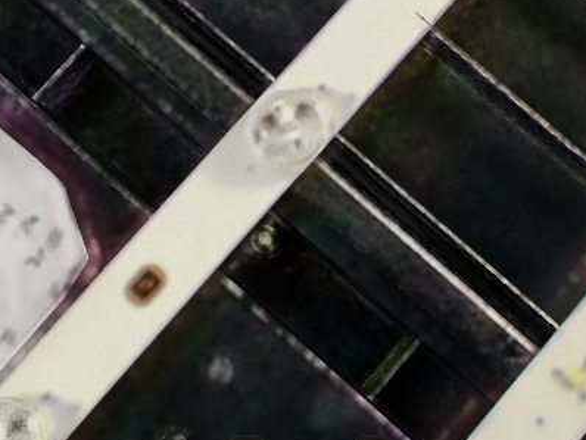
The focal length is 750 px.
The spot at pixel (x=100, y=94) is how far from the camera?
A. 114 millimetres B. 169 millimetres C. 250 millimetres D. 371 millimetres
B

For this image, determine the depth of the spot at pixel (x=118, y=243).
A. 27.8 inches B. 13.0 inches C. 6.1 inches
C

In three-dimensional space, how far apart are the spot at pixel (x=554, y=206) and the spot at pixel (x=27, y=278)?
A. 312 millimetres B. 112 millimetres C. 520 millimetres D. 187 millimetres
B

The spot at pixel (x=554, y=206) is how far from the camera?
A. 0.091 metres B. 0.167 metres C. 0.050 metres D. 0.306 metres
B

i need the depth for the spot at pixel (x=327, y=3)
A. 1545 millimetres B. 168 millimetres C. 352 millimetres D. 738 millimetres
B

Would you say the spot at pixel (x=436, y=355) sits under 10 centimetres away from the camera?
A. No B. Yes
A

